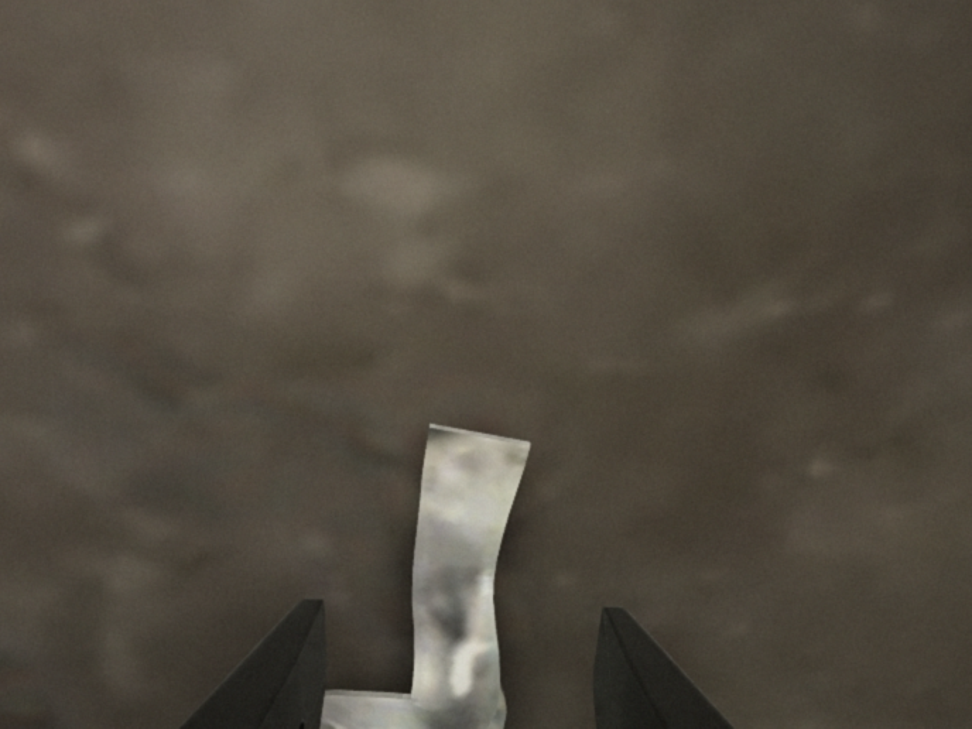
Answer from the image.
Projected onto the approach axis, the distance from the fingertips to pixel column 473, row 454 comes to 1cm.
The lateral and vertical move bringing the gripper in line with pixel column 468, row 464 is 0cm to the right and 2cm up.
